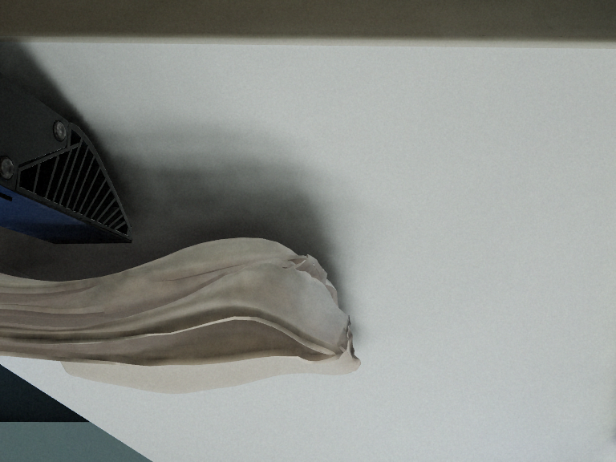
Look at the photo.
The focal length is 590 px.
(1) What is the depth value of the point at column 244, row 431, in mm? Reply in plain English.
Solution: It's about 479 millimetres away.
(2) What is the depth value of the point at column 529, row 143, in mm? Reply in plain English.
Solution: It's about 160 millimetres away.
(3) What is the depth value of the point at column 147, row 329, in mm? Reply in plain English.
Solution: It's about 159 millimetres away.
(4) What is the depth value of the point at column 401, row 35, in mm? Reply in plain English.
Solution: It's about 133 millimetres away.
(5) What is the depth value of the point at column 584, row 54, in mm? Reply in plain English.
Solution: It's about 133 millimetres away.
